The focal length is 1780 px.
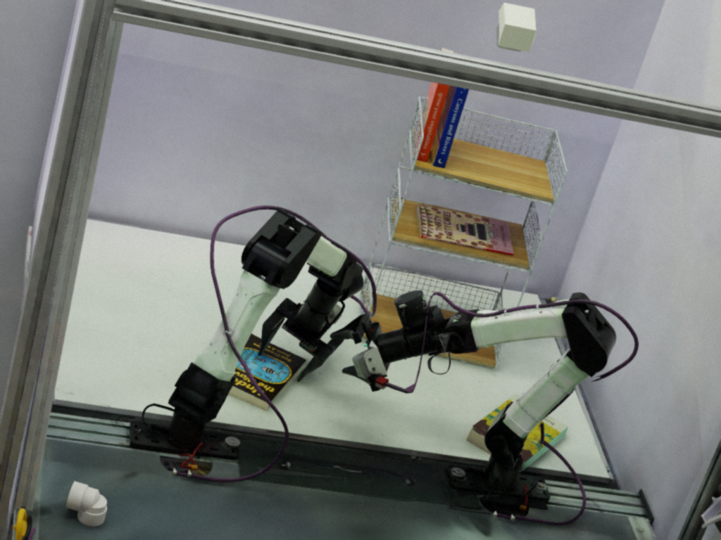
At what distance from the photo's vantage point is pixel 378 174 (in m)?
3.921

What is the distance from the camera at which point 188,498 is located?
311.9 cm

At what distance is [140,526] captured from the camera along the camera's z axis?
301.8 cm

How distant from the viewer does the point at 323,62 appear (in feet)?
12.342

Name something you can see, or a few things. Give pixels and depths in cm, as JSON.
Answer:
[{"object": "white pipe elbow", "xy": [80, 499], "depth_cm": 296.4}]

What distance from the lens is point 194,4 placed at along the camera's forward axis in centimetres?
256.9

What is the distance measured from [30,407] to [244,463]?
502 mm

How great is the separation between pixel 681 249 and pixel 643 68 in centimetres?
52.0

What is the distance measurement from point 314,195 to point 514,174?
1.662 ft

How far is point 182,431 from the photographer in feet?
10.537

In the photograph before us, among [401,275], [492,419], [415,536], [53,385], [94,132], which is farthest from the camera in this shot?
[401,275]

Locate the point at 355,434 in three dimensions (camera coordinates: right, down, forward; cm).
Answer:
(-0.9, 31.7, 343.1)

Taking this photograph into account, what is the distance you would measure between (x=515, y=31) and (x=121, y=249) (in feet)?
4.566

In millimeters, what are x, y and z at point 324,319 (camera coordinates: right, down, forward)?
(-70, 97, 3485)

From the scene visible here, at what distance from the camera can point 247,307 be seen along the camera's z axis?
10.448 ft

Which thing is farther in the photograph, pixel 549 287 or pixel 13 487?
pixel 549 287

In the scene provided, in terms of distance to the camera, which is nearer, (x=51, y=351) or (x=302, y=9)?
(x=51, y=351)

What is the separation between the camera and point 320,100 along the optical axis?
12.493ft
